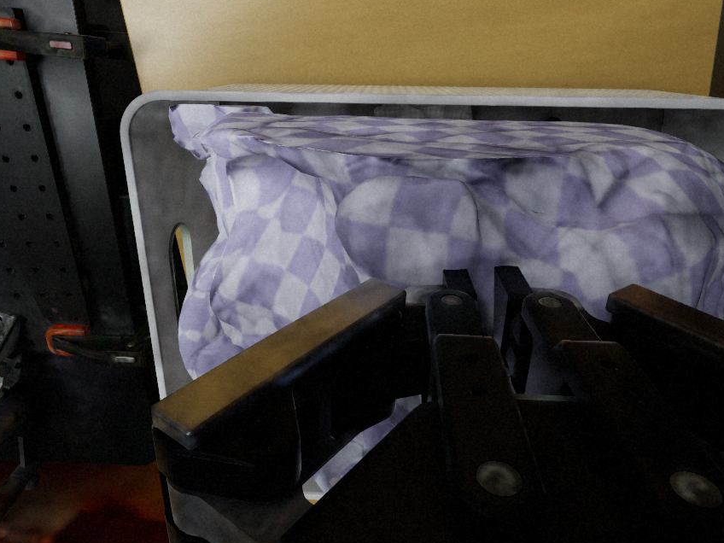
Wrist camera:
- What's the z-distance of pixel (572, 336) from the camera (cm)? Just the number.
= 11.1
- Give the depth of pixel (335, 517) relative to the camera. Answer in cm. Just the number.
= 7.3
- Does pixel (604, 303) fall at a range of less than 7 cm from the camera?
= no
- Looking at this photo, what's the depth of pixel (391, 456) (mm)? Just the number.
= 83
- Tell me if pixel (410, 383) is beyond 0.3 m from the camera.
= no
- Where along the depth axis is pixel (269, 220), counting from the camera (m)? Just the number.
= 0.202
